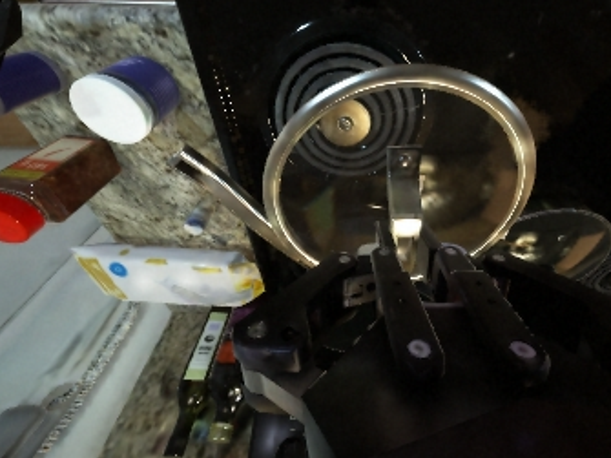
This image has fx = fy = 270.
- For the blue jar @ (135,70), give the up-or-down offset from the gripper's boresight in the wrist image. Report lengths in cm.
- From the hand camera's perspective, the blue jar @ (135,70) is offset from the gripper centerline by 11.0 cm up.
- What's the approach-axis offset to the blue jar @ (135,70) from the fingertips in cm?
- Measured along the approach axis, the fingertips are short of the blue jar @ (135,70) by 15.4 cm.
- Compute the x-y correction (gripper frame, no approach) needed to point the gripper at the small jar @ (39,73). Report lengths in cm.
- For a straight-on approach to the small jar @ (39,73), shift the end effector 36.3 cm left and 10.8 cm up.
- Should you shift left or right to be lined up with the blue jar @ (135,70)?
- To grasp the blue jar @ (135,70), the jaws have to slide left.
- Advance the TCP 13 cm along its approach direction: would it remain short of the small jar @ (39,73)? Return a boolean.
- True
